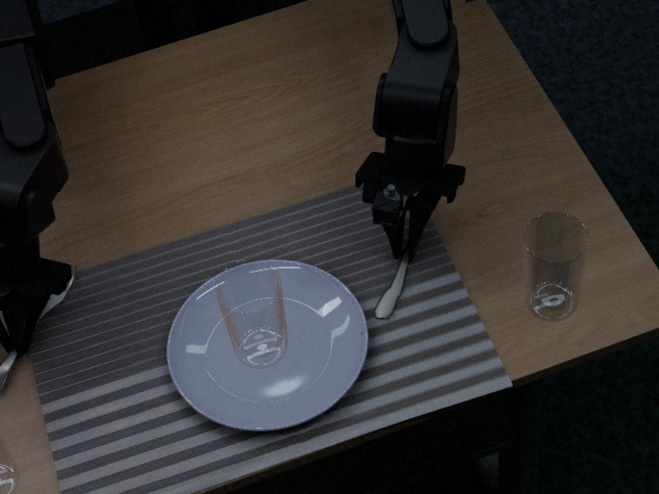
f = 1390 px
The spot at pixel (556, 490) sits 208 centimetres from the camera.
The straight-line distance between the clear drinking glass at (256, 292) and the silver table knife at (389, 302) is 15 centimetres.
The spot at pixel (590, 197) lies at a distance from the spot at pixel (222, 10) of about 79 centimetres.
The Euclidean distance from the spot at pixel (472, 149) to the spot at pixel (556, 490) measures 73 centimetres.
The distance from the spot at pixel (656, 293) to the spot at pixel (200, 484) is 50 centimetres.
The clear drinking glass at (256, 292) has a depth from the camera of 137 centimetres.
